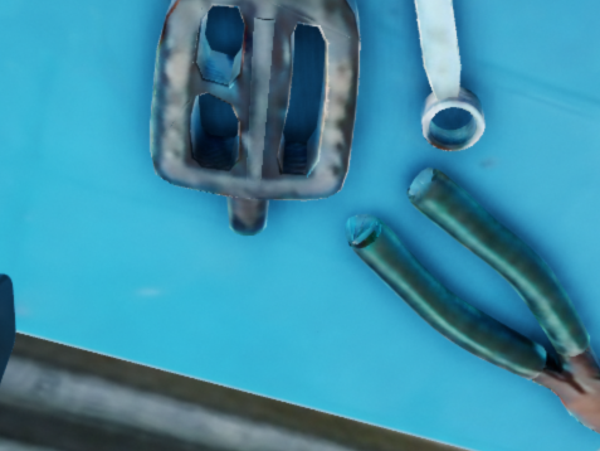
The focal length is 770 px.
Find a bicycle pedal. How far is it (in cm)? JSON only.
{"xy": [240, 173], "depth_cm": 25.4}
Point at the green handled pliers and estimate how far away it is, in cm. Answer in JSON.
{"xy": [569, 376], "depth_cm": 31.6}
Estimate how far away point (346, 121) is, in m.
0.240
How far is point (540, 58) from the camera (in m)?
0.247
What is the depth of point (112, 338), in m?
0.333
